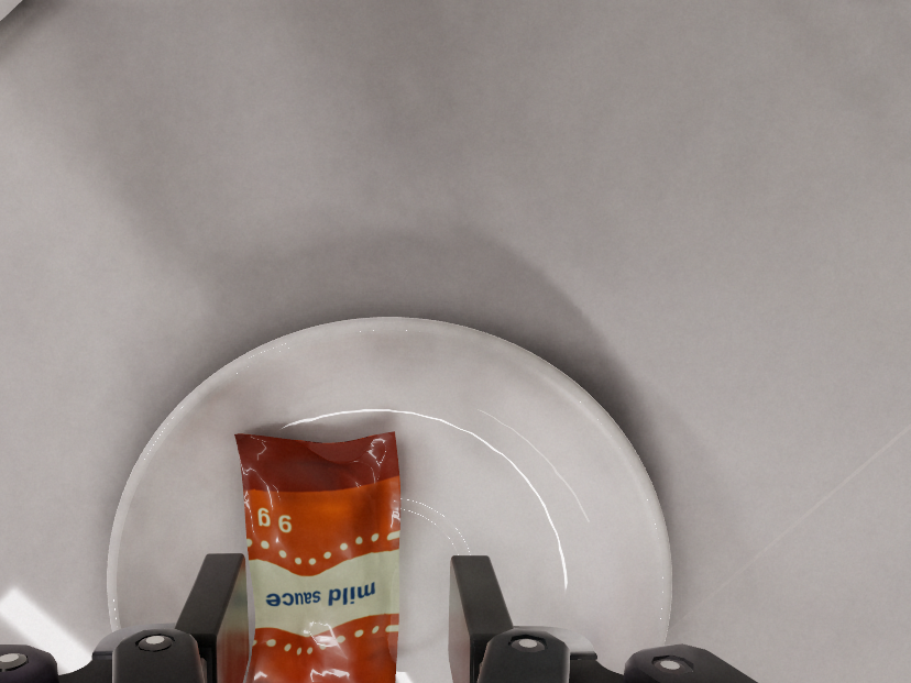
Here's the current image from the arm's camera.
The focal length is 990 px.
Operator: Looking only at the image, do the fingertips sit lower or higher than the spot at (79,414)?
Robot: Lower.
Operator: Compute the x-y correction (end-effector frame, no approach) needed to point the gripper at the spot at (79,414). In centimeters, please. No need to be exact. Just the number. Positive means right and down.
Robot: [-6, -3]
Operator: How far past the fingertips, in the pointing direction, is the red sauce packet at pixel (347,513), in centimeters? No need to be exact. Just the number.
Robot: 3
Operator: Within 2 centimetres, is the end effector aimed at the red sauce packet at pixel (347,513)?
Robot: Yes.
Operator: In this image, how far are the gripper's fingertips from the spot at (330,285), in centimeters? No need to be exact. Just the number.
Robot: 7
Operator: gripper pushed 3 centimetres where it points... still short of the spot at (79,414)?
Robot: Yes.
